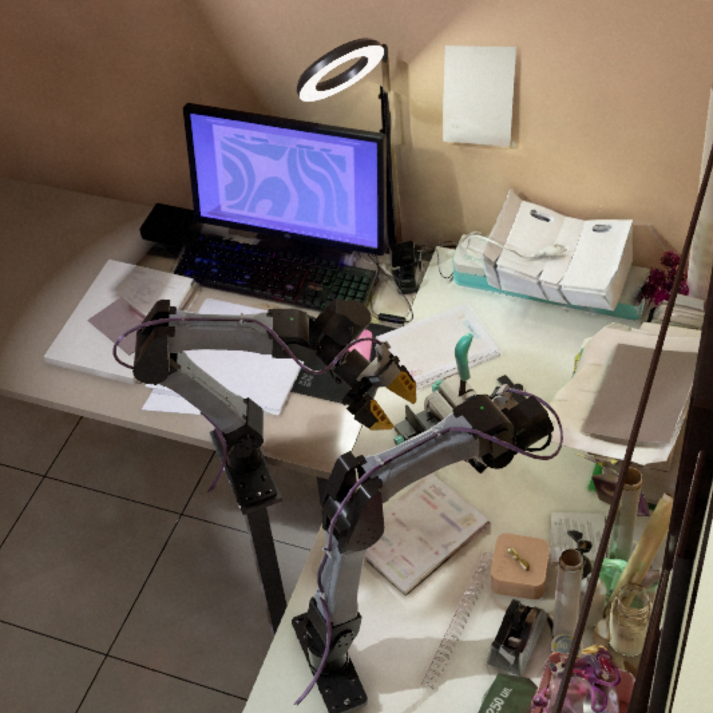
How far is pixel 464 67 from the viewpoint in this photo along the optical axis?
262.2cm

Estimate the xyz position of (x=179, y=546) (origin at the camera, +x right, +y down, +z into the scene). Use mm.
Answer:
(-447, 480, 3397)

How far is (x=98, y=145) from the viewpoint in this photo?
3170 mm

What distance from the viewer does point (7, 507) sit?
3.515 meters

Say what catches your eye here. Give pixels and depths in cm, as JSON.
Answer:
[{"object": "white cardboard box", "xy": [595, 273], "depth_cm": 269.1}, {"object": "clear glass jar", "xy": [630, 642], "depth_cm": 226.0}, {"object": "whitish hollow tube", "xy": [569, 622], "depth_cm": 224.7}, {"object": "computer monitor", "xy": [296, 201], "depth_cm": 285.3}, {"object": "black keyboard", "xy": [244, 273], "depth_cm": 294.0}]

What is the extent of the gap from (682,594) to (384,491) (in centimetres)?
94.1

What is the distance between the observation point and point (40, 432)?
3677 millimetres

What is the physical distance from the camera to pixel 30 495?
139.21 inches

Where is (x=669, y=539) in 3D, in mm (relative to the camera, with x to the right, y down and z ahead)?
(486, 285, 2116)

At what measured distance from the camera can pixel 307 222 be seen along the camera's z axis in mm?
2879

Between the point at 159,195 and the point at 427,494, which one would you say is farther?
the point at 159,195

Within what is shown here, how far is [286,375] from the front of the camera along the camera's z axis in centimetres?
275.9

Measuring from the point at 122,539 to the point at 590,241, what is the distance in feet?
4.764

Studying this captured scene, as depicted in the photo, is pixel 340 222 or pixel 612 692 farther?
pixel 340 222

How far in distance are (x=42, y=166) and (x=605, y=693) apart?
1938 millimetres

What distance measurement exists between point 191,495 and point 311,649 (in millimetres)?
1307

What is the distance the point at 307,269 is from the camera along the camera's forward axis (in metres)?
2.929

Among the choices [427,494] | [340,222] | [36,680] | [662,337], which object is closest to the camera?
[662,337]
